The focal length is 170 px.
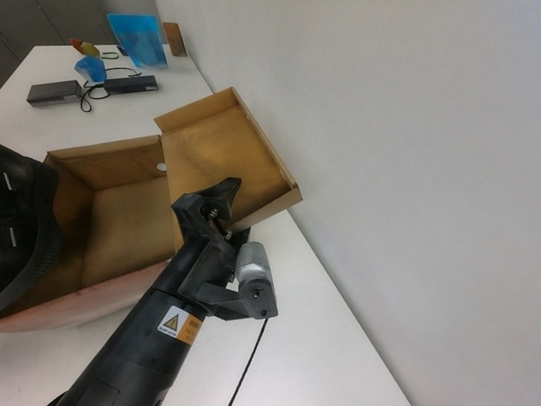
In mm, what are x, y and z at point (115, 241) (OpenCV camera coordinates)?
(-339, 84, 365)

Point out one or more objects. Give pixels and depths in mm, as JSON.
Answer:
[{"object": "laptop charger", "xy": [112, 86], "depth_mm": 703}, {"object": "blue bag", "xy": [145, 54], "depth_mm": 860}, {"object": "small blue block", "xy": [91, 72], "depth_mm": 744}]

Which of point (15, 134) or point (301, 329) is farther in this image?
point (15, 134)

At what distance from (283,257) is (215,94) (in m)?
0.404

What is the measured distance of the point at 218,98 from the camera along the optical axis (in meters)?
0.389

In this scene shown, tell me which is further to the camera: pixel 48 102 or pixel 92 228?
pixel 48 102

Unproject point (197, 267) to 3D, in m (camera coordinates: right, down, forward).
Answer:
(-0.062, 0.055, 0.143)

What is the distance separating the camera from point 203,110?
0.396 meters

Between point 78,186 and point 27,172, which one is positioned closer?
point 27,172

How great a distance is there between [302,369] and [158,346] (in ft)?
0.909

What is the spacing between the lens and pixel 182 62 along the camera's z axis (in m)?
1.013

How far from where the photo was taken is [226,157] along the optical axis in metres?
0.324

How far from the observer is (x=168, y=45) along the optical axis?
1.169m

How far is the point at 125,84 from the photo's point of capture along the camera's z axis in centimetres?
72.3

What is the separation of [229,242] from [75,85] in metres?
1.006

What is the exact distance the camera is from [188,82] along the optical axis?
0.858m

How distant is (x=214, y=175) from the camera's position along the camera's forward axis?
0.999 ft

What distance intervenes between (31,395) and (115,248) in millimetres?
213
